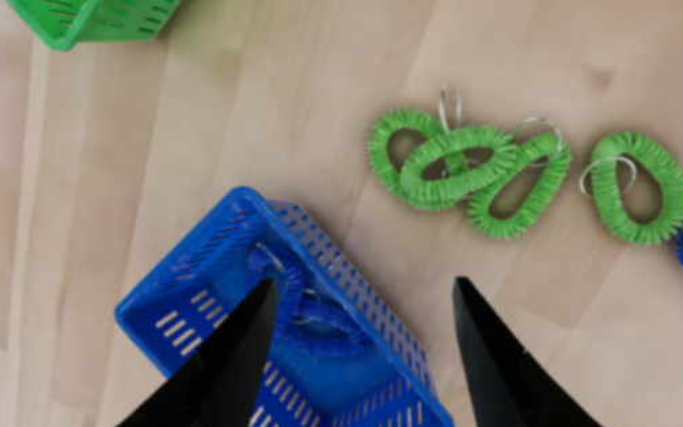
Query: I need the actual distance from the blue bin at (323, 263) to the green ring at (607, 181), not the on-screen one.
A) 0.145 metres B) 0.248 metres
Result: A
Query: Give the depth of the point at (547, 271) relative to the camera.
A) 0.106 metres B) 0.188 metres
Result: B
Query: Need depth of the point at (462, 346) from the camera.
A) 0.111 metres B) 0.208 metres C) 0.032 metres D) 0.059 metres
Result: A
